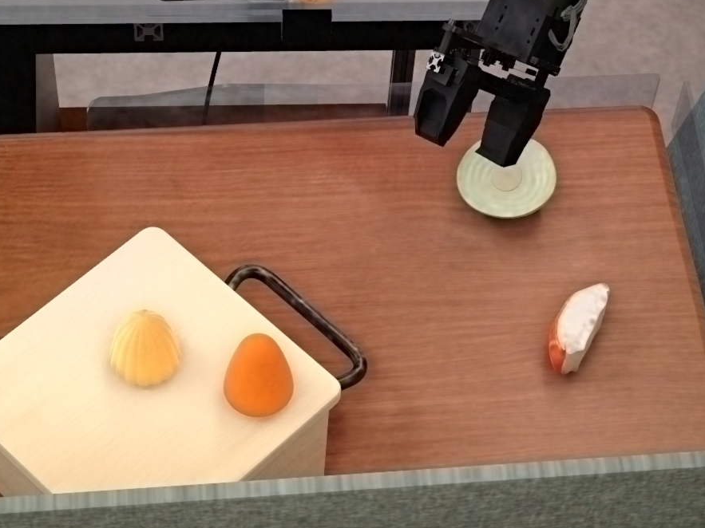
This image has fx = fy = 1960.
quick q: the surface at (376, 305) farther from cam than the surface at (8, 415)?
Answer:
Yes
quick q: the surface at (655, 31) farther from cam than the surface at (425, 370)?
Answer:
Yes
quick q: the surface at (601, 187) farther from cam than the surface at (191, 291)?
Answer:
Yes
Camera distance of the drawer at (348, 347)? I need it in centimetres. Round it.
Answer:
110 centimetres
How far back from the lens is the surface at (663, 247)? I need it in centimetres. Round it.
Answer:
120 centimetres
